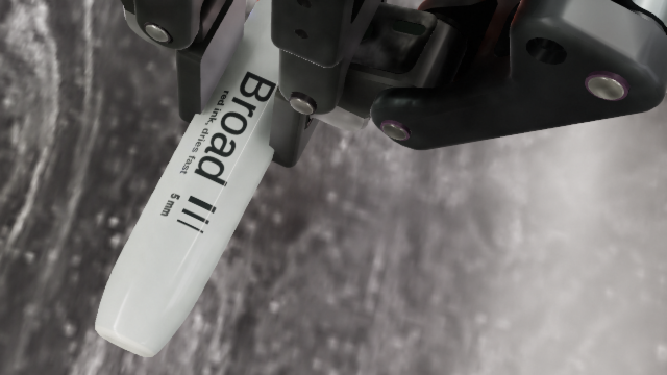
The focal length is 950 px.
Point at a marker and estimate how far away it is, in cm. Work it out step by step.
Pixel: (235, 151)
Edge pixels: (170, 160), (248, 202)
Apparent size = √((248 − 170)² + (202 − 160)²) = 89 px
Real size ≈ 2.0 cm
Depth = focal length × real size ÷ apparent size = 950 × 2.0 ÷ 89 = 21.3 cm
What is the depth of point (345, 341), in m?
0.283
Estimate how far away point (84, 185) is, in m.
0.289
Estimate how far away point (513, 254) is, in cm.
29.9
